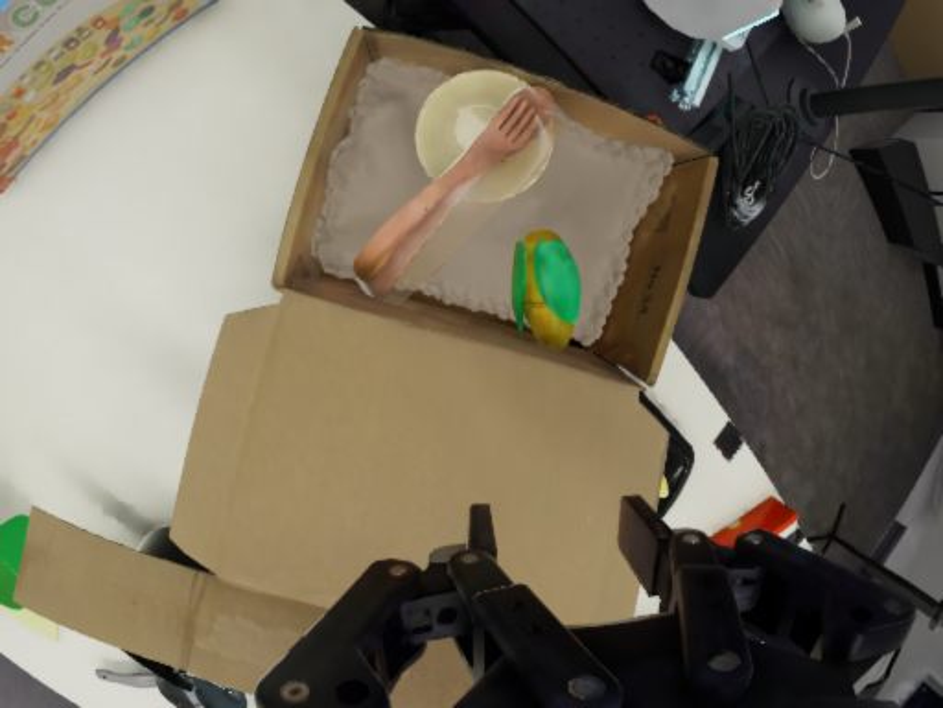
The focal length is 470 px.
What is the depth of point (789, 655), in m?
0.06
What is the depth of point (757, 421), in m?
1.57
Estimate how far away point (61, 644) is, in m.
0.35
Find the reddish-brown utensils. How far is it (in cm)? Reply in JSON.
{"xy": [514, 153], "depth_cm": 24.9}
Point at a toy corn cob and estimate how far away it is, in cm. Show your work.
Pixel: (546, 299)
Opposite edges: (510, 289), (580, 289)
Size in pixels = 580 - 510 = 70 px
Actual size ≈ 4.7 cm
Depth = focal length * actual size / size in pixels = 470 * 4.7 / 70 = 31.6 cm
